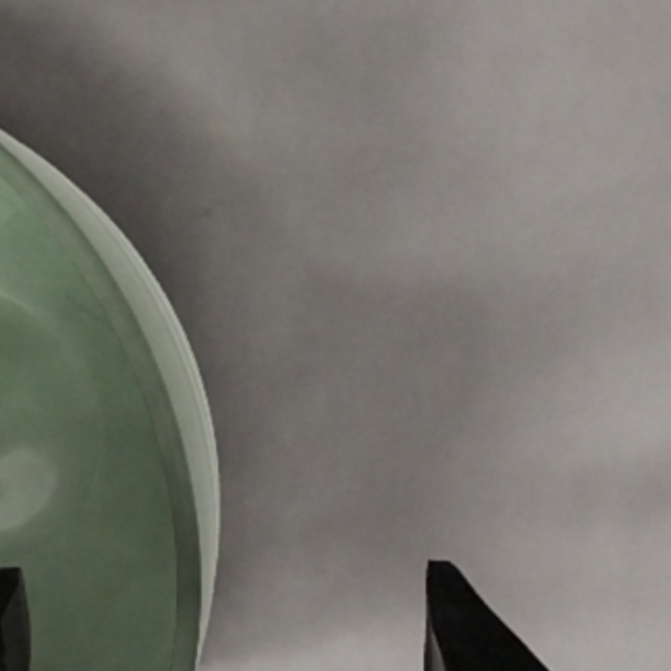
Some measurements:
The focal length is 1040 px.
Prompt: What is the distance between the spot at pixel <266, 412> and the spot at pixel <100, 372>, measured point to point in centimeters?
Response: They're about 3 centimeters apart.

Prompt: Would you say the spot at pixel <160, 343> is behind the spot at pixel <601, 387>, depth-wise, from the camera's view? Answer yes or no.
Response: no

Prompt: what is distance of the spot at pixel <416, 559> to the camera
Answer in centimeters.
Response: Looks like 18 centimeters.

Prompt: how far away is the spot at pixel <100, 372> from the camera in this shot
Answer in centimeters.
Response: Roughly 19 centimeters from the viewpoint.

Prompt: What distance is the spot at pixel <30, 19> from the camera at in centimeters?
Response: That's 18 centimeters.

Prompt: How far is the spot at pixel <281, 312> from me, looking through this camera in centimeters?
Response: I'd estimate 18 centimeters.

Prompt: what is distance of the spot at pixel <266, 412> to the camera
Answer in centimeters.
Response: 19 centimeters or so.

